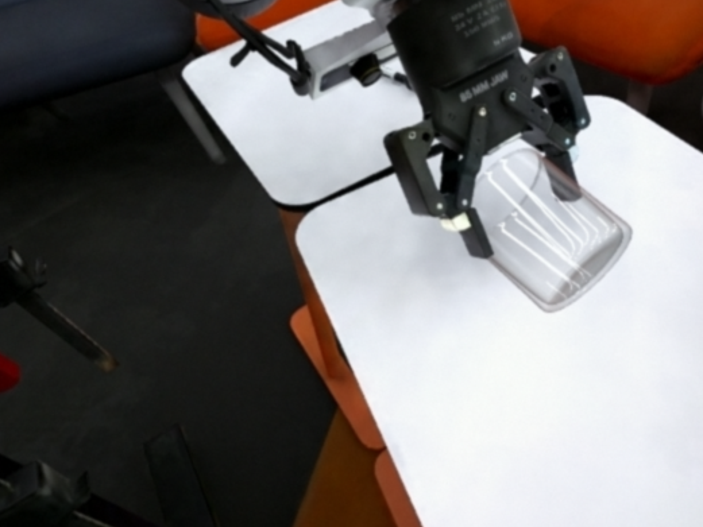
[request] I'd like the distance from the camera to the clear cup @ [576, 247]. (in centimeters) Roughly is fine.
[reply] 29 centimeters.
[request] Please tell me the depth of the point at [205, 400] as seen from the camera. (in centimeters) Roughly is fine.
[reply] 109 centimeters.
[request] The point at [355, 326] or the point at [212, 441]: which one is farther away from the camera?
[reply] The point at [212, 441].
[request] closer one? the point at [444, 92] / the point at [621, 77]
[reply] The point at [444, 92].
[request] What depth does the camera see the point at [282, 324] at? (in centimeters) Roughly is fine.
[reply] 118 centimeters.
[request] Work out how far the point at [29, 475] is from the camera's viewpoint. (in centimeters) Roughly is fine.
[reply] 27 centimeters.
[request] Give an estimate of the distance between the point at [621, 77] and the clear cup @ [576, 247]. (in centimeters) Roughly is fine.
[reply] 160 centimeters.
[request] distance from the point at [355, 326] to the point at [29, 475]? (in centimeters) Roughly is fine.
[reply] 21 centimeters.
